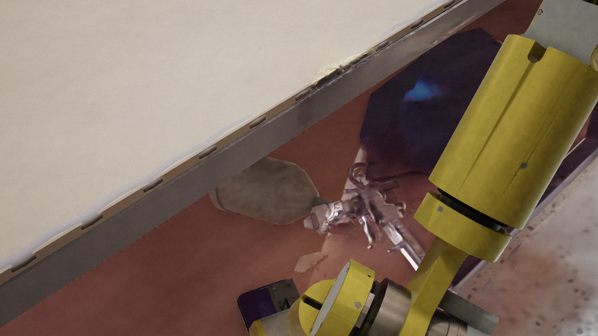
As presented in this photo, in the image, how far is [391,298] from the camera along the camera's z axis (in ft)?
1.399

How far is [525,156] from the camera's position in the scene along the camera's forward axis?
392 millimetres

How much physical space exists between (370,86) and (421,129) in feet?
1.851

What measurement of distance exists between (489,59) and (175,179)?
944 millimetres

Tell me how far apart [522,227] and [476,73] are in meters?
0.834

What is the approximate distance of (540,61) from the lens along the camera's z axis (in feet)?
1.268

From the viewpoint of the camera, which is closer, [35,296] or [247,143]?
[35,296]

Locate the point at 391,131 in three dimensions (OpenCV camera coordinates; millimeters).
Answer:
(152, -60, 1104)

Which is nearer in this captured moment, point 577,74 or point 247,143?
point 577,74

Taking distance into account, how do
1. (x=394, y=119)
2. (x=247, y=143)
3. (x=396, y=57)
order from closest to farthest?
(x=247, y=143)
(x=396, y=57)
(x=394, y=119)

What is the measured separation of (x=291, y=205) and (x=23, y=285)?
526 millimetres

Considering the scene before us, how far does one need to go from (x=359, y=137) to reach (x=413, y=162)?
107 millimetres

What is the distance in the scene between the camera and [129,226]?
42.3 cm

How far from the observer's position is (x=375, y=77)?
54.3 centimetres

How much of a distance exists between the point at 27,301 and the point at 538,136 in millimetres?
313

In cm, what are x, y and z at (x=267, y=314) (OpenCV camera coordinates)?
(-3.7, 17.6, 80.9)

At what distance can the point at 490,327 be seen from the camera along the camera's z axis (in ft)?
1.429

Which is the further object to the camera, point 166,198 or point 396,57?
point 396,57

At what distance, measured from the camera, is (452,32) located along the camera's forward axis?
59.6 centimetres

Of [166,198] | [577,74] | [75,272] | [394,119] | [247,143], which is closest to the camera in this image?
[577,74]

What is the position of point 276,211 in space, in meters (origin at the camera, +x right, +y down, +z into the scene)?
(-0.030, 0.058, 0.893)

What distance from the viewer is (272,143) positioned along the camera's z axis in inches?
19.18

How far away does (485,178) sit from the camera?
0.396 meters
